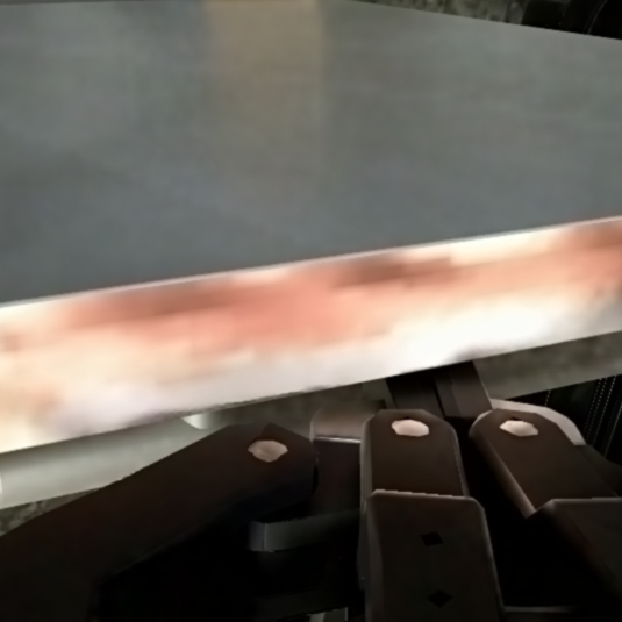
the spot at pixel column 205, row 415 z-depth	17.7 cm
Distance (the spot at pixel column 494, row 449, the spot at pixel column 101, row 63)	21.4 cm
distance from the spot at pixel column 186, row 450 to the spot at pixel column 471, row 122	12.6 cm
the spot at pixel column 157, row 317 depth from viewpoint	12.2 cm
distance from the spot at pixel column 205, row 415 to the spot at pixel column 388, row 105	9.7 cm
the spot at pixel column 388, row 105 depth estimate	23.9 cm
